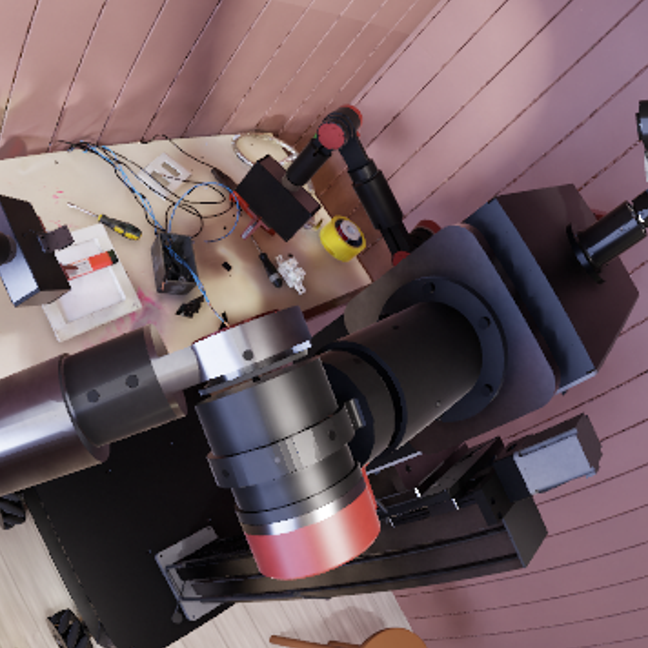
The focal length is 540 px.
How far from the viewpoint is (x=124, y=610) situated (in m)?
1.052

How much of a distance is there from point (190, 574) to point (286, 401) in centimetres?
100.9

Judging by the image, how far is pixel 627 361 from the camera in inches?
47.67

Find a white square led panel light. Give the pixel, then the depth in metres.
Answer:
[121, 299], 0.867 metres

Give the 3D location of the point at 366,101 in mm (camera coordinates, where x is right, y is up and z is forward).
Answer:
(142, 625, 1456)

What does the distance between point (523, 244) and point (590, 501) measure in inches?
48.85

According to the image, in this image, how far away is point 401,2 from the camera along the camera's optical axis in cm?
114.3

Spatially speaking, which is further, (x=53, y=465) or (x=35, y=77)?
(x=35, y=77)

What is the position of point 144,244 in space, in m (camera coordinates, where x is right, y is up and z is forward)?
(-0.330, 0.149, 0.959)

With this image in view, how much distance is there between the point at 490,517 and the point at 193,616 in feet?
2.903

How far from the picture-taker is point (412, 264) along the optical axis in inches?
17.06

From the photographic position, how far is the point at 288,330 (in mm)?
273

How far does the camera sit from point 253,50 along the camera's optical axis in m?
1.017

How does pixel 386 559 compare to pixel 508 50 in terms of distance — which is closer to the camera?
pixel 386 559

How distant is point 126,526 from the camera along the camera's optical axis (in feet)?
3.771

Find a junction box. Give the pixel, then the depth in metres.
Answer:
(181, 284), 0.921 metres

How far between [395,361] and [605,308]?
274 mm

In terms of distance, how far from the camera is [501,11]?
3.745ft

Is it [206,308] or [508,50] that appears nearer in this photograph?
[206,308]
